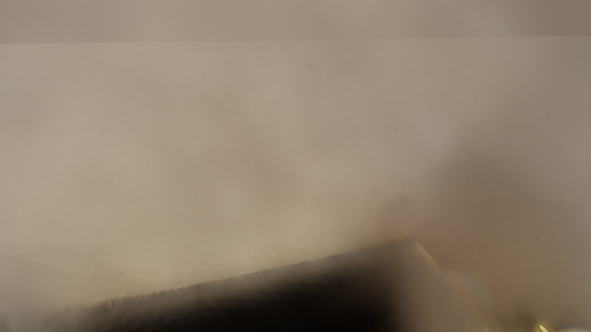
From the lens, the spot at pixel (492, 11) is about 91 cm away.
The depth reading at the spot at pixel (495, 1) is 92 cm.
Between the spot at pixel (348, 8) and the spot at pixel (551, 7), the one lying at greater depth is the spot at pixel (551, 7).
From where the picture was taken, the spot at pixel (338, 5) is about 78 cm away.
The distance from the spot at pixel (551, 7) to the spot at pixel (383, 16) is 60 cm.
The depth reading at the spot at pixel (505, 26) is 92 cm.
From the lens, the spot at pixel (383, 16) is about 81 cm away.
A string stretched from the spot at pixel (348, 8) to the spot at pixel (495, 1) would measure 48 cm.
